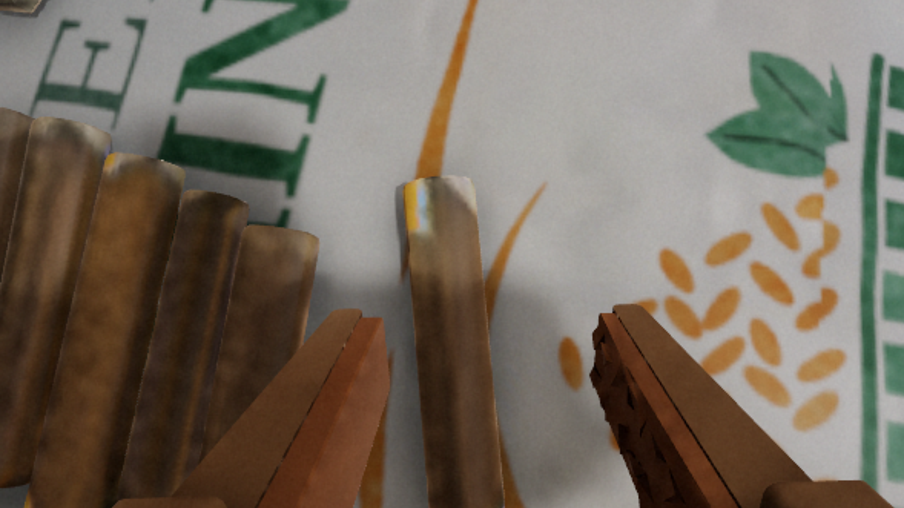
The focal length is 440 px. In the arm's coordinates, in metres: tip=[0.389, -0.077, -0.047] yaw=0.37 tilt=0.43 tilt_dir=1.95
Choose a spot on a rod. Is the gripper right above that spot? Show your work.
Rod: pixel (470, 458)
Where the gripper would land: (487, 332)
Error right in the image ≈ -0.004 m
Error up in the image ≈ -0.026 m
Image right, in the arm's axes = (cos(yaw), sin(yaw)) = (cos(0.37), sin(0.37)) = (0.932, 0.362)
Image up, in the arm's axes = (-sin(yaw), cos(yaw)) = (-0.362, 0.932)
Move = error right × image right + error up × image up = -0.004 × (0.932, 0.362) + (-0.026) × (-0.362, 0.932) = (0.006, -0.026) m
Goal = tip + move = (0.389, -0.077) + (0.006, -0.026) = (0.395, -0.103) m
Length of the move = √(0.006² + (-0.026)²) = 0.027 m
Lined up (within 0.02 m)? 0.027 ≥ 0.02, so no
